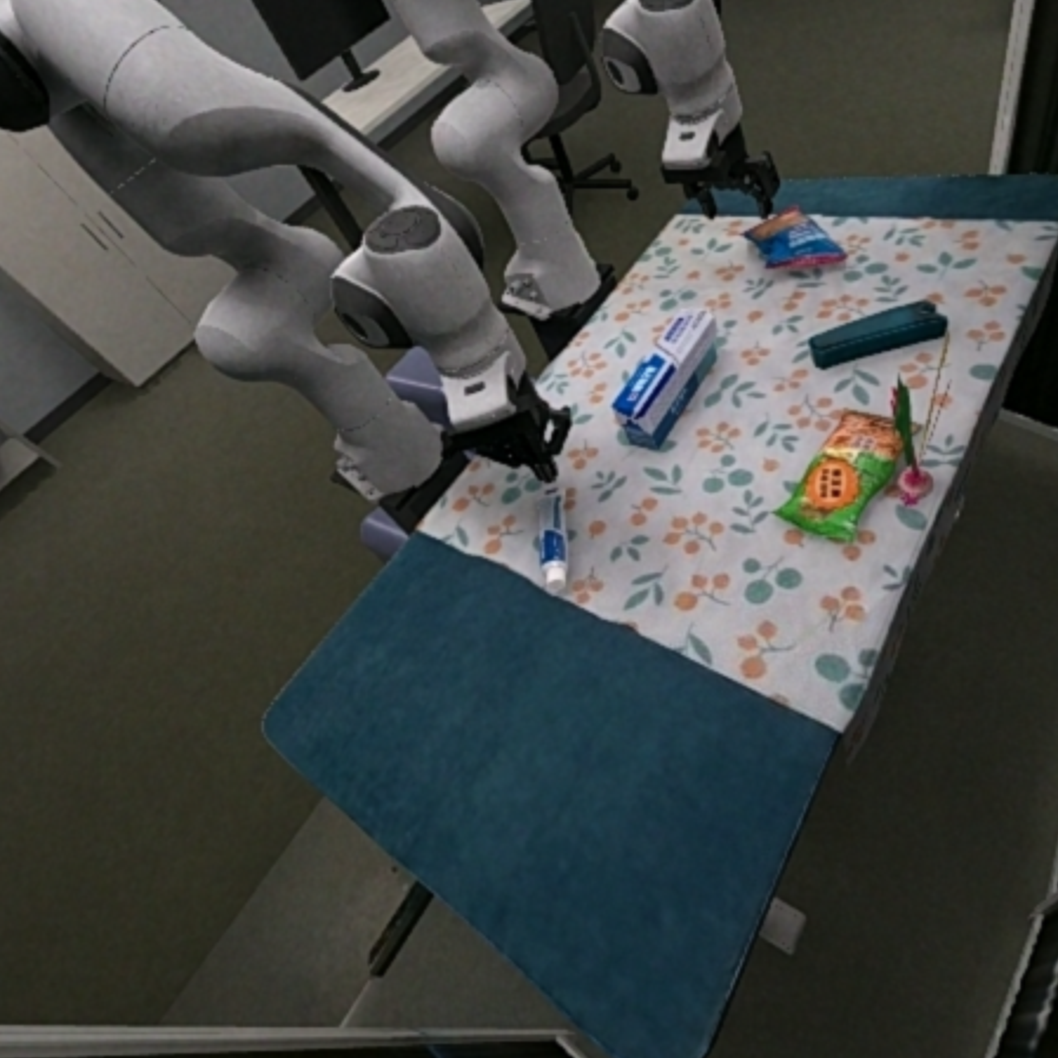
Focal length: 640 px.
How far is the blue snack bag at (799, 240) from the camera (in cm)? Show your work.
True size ~ 11.2 cm
Endpoints: (766, 267), (818, 226)
Apparent size = sqrt((818 - 766)**2 + (267 - 226)**2) = 66 px
Depth = focal length * true size / apparent size = 640 * 11.2 / 66 = 108.6 cm
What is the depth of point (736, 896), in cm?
58.5
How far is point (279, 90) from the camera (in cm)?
60.0
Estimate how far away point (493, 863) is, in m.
0.673
